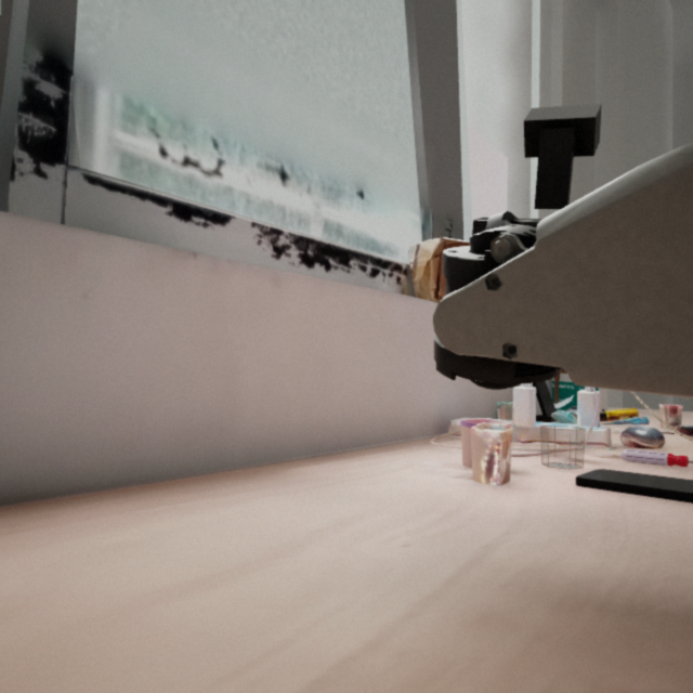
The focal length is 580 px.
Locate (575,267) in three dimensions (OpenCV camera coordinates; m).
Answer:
(0.087, -0.030, 0.221)

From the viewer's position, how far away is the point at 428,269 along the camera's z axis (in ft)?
3.306

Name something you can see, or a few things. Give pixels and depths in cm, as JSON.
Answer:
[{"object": "hexagonal block", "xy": [485, 468], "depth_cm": 53.5}, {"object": "smartphone", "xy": [684, 493], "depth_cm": 47.9}, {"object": "white charger", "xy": [525, 415], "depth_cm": 84.8}]

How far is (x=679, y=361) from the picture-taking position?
0.205 m

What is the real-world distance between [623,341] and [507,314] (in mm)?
46

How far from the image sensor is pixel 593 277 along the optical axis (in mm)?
217

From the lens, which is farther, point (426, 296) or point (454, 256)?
point (426, 296)

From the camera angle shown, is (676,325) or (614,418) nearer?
(676,325)

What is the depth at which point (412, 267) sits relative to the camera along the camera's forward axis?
1027 mm

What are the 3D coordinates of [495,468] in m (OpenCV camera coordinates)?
(0.136, 0.111, 0.531)

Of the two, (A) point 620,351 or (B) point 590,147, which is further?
(B) point 590,147

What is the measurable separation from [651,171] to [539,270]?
5.1 cm

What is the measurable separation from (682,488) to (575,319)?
1.170 ft

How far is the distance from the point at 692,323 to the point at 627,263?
3.0 cm

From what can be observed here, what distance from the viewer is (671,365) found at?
0.680 ft

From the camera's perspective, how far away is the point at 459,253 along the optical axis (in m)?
0.280

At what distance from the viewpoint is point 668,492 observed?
0.487m

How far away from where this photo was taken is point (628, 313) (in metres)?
0.212
